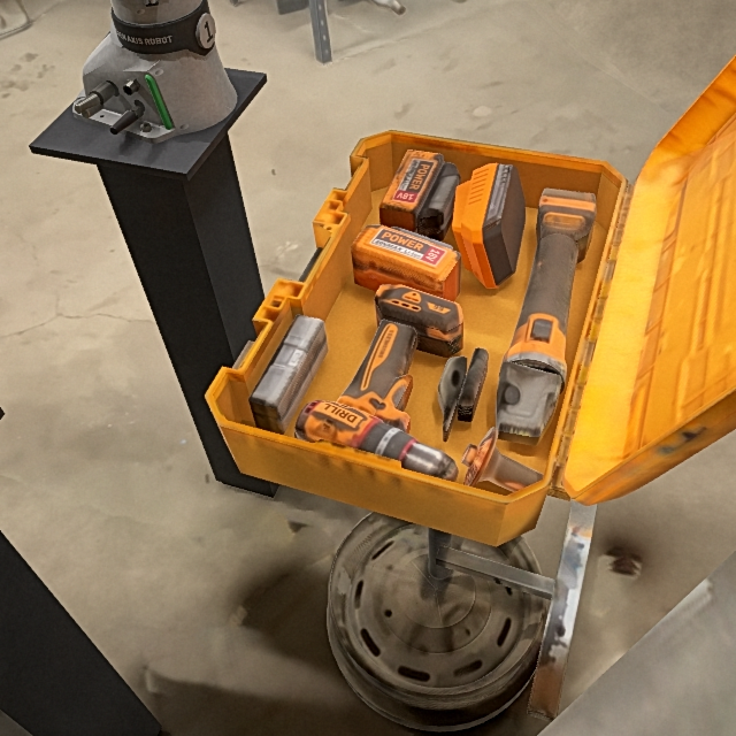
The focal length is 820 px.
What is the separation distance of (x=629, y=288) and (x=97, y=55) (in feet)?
2.390

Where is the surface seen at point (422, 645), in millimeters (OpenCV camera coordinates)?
(94, 475, 1398)

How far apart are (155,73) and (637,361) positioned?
0.673 meters

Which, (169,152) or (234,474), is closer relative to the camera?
(169,152)

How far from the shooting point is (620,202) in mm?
928

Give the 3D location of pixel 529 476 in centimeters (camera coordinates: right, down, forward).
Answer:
(15.0, 10.1, 75.8)

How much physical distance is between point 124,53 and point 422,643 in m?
1.023

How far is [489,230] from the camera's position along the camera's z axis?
90.3cm

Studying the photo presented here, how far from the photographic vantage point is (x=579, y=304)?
93.8 cm

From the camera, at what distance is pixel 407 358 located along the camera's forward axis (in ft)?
2.794

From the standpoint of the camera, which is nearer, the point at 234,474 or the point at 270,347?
the point at 270,347

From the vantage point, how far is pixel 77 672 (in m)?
1.123

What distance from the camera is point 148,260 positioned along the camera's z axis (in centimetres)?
125.7

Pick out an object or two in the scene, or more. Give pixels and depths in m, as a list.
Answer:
- angle grinder (521, 422): 0.788 m
- orange battery charger (474, 223): 0.908 m

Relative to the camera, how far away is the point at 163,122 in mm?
1055

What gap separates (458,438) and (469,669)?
27.79 inches

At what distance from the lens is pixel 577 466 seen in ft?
2.278
